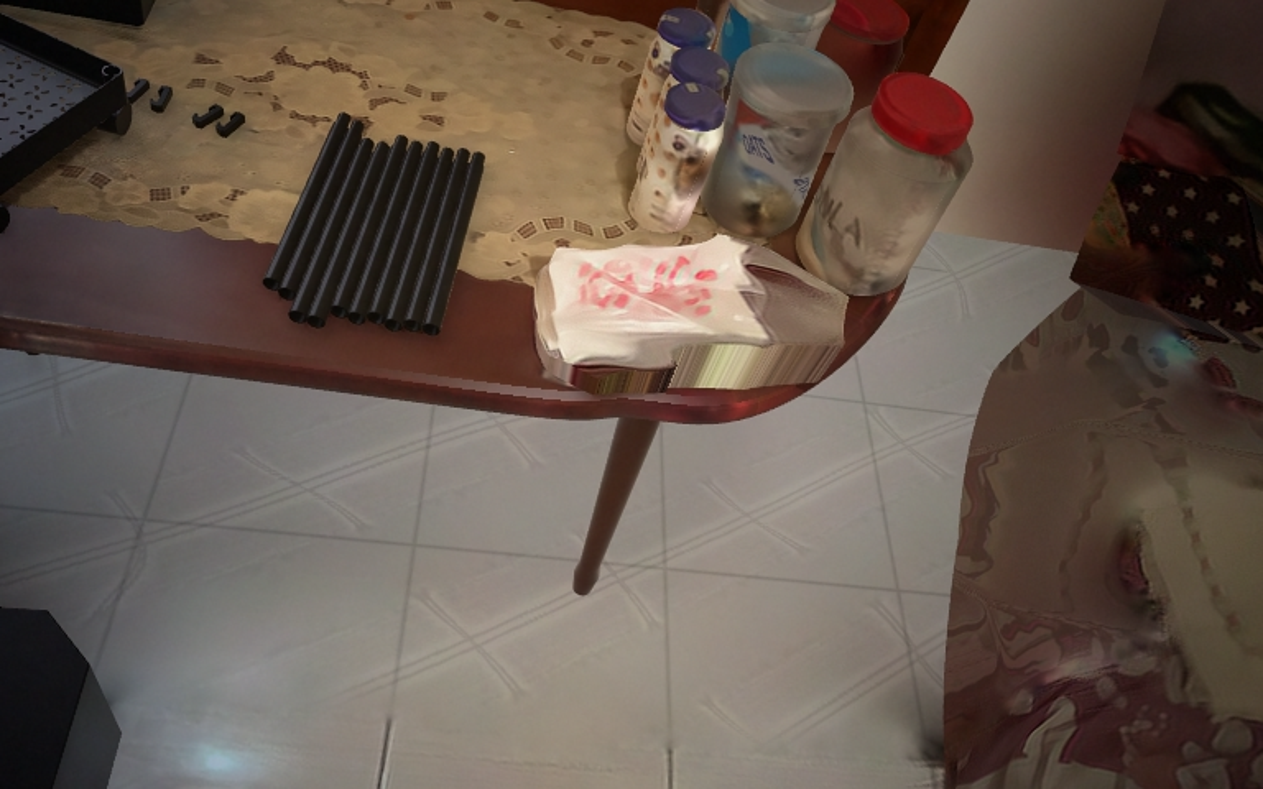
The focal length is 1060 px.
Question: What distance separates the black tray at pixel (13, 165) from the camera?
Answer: Around 91.8 cm.

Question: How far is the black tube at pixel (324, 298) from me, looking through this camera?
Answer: Around 93.7 cm.

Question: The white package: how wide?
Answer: Around 13.3 cm.

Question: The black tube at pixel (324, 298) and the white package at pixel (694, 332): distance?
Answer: Around 32.8 cm.

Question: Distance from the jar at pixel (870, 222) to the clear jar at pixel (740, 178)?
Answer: Around 13.8 cm.

